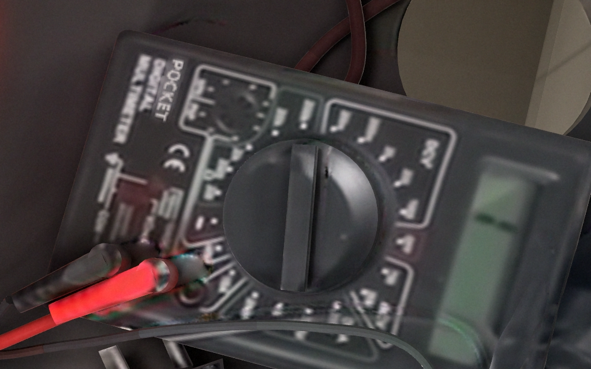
depth at the spot at <393, 123>: 51 cm
distance camera to the red cable at <314, 57>: 55 cm
measured depth of the spot at <124, 323>: 52 cm
distance from camera to the spot at <422, 108>: 51 cm
camera-to-spot at <378, 322> distance: 51 cm
the spot at <410, 194> depth value: 51 cm
real distance the spot at <565, 359> to the spot at <422, 108>: 7 cm
distance the red cable at <314, 57> to the spot at <393, 123>: 4 cm
